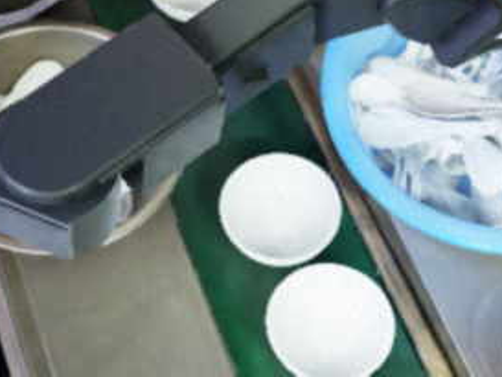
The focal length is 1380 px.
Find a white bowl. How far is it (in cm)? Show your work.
Pixel: (352, 342)
Opposite edges: (266, 319), (393, 319)
Span in pixels = 393 - 266 = 127 px
Real span ≈ 11.6 cm
Depth = focal length * real span / span in pixels = 1380 * 11.6 / 127 = 126.0 cm
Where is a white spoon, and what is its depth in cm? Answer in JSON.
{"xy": [390, 124], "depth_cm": 129.6}
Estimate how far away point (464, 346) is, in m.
1.262
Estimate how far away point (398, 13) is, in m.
1.069
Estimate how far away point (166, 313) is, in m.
1.302
